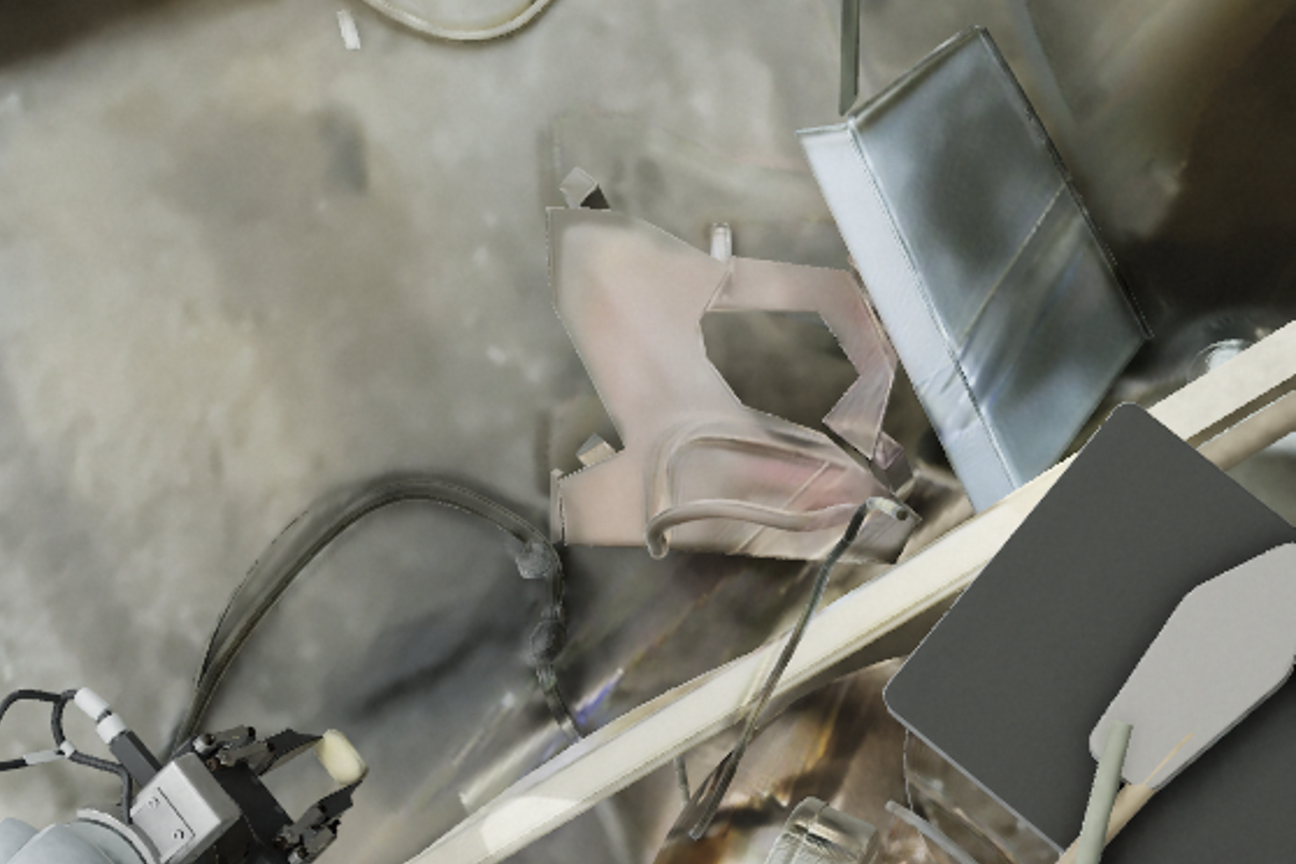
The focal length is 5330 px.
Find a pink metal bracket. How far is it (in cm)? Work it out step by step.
Pixel: (690, 474)
Opposite edges: (585, 365), (898, 365)
Size in pixels = 898 - 585 = 313 px
Real size: about 17.2 cm
Depth = focal length * real size / size in pixels = 5330 * 17.2 / 313 = 292.9 cm
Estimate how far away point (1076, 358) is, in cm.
296.2
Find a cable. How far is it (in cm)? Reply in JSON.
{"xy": [542, 560], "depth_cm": 301.6}
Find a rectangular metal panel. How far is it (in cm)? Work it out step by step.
Pixel: (992, 212)
Opposite edges: (892, 80), (1072, 440)
Size in pixels = sqrt((1072 - 892)^2 + (440 - 80)^2) = 402 px
Real size: about 23.0 cm
Depth = focal length * real size / size in pixels = 5330 * 23.0 / 402 = 305.0 cm
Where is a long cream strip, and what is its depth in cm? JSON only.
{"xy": [704, 702], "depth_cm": 273.1}
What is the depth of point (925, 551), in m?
2.586
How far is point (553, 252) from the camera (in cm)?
294.1
